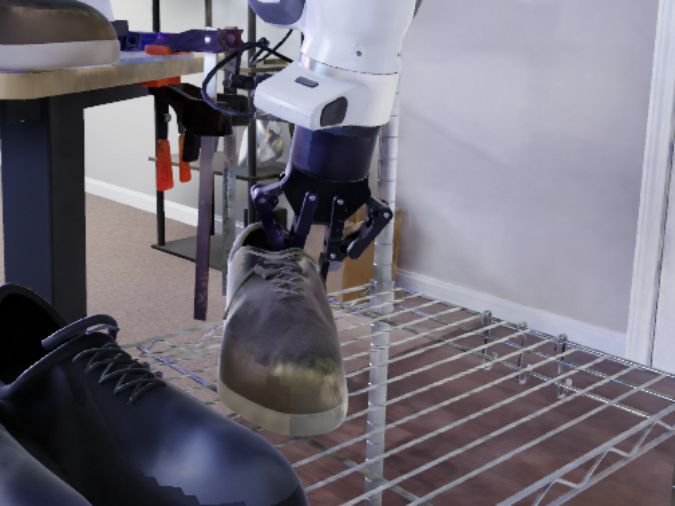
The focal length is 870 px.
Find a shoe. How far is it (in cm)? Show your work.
Location: (303, 351)
Edge pixels: (223, 329), (337, 329)
Apparent span = 337 - 223 = 114 px
True span ~ 9.3 cm
Depth = focal length * true span / apparent span = 870 * 9.3 / 114 = 71.0 cm
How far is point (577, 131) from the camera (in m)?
2.410
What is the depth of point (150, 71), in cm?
102.3
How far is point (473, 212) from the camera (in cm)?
270.1
